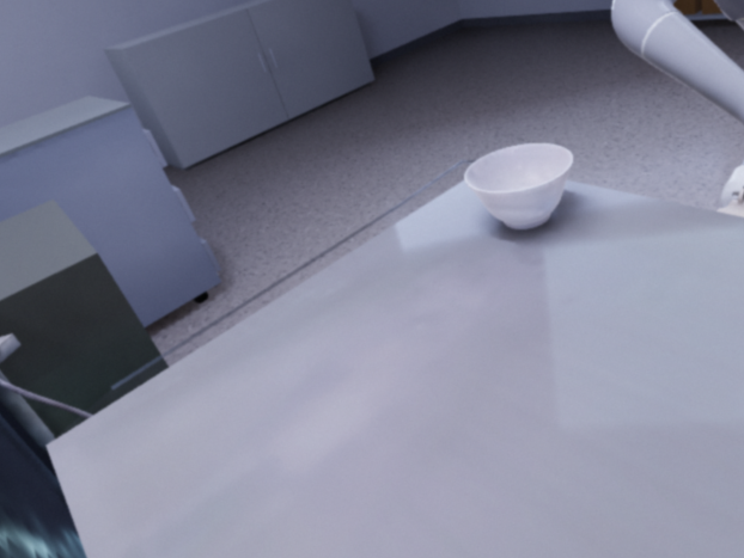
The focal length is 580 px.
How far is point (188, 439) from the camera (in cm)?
50.7
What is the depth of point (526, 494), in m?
0.385
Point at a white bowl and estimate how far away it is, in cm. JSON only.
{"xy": [517, 184], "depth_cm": 72.1}
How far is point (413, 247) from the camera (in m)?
0.700
